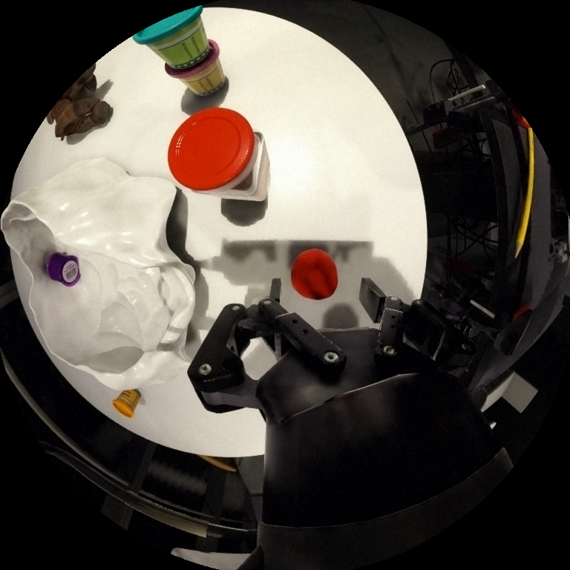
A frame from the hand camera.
- If I'm looking through this camera, how far away is the red ball near [310, 272]?
- about 16 centimeters
- Estimate how far from the lens point [209, 349] is.
- about 8 centimeters
- what's the real distance the white bag near [107, 326] to the red ball near [310, 272]
- about 30 centimeters
- Need the farther of the play dough tub near [125, 397] and the white bag near [107, 326] from the camera.
- the play dough tub
- Point [446, 441] nearer to the lens than point [355, 330]?
- yes
- Is the gap between the camera and point [176, 159] smaller than 3.1 centimeters?
- no
- Tell me how far into the scene point [157, 195] sits, measured from the camera.
- about 14 centimeters
- Quick one: point [309, 456] or point [175, 147], which is farther out from the camera?
- point [175, 147]
